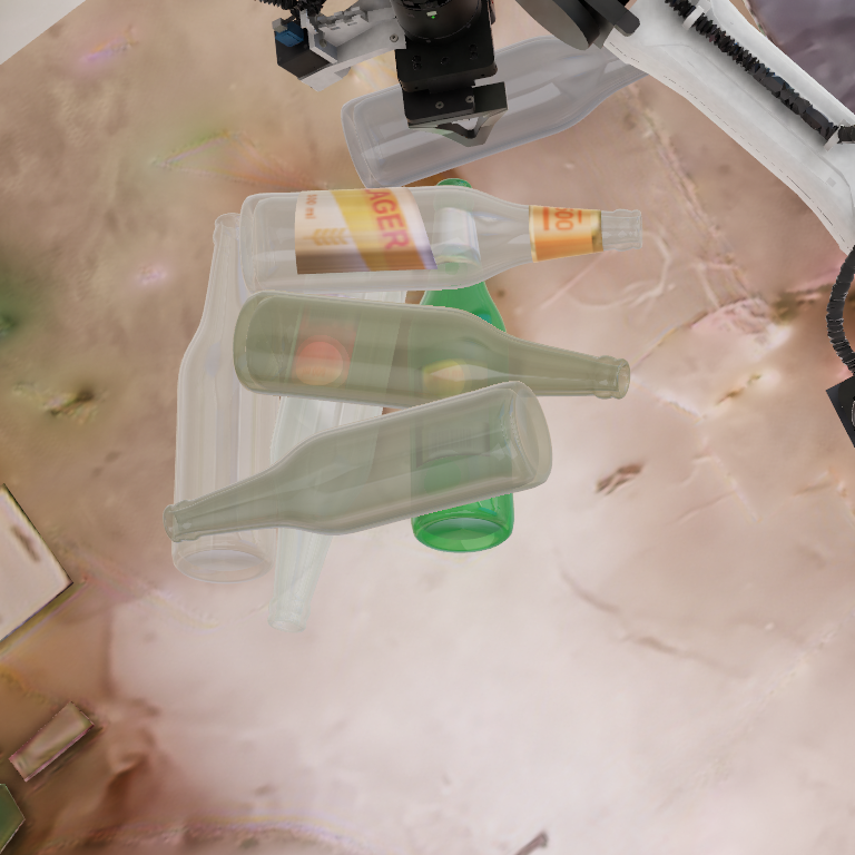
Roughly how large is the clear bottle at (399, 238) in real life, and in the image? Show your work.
Real span ≈ 27.6 cm
Edges: (239, 245), (642, 229)
Span in the image = √((642 − 239)² + (245 − 229)²) = 403 px
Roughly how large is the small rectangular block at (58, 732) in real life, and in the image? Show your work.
Real span ≈ 6.0 cm
Edges: (16, 769), (82, 713)
Span in the image = √((82 − 16)² + (769 − 713)²) = 87 px
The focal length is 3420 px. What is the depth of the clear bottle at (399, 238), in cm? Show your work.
Depth = focal length × real span ÷ span in the image = 3420 × 27.6 ÷ 403 = 234.2 cm
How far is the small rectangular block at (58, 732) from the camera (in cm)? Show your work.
Depth = focal length × real span ÷ span in the image = 3420 × 6.0 ÷ 87 = 235.9 cm
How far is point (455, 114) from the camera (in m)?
2.262
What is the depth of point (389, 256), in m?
2.332
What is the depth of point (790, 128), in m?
1.895
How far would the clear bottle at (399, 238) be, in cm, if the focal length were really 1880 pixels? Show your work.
Depth = focal length × real span ÷ span in the image = 1880 × 27.6 ÷ 403 = 128.8 cm
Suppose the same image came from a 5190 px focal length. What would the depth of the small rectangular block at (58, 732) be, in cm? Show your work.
Depth = focal length × real span ÷ span in the image = 5190 × 6.0 ÷ 87 = 357.9 cm
